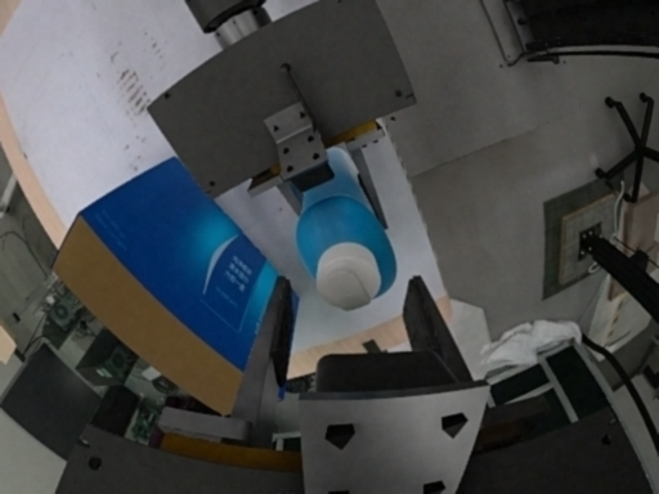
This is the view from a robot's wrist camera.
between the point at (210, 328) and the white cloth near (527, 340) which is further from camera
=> the white cloth near (527, 340)
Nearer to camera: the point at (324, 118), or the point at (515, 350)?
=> the point at (324, 118)
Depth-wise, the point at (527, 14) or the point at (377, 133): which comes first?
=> the point at (377, 133)
